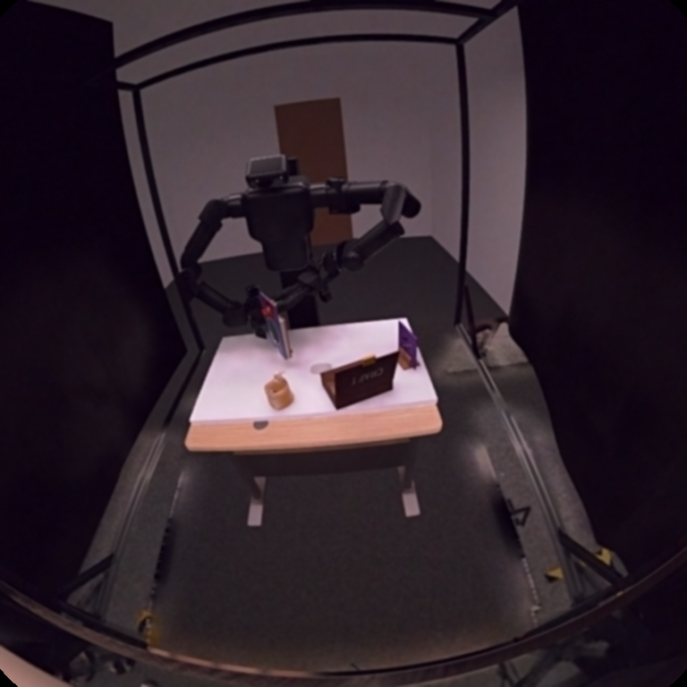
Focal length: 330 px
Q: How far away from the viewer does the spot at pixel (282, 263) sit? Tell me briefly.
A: I'd estimate 1266 mm.
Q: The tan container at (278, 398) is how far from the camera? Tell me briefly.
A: 962 mm or so.
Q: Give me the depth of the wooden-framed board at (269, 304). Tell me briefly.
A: Maybe 1034 mm.
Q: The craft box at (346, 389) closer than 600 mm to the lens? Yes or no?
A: No
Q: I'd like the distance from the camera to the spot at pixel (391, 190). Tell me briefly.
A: 921 mm or so.
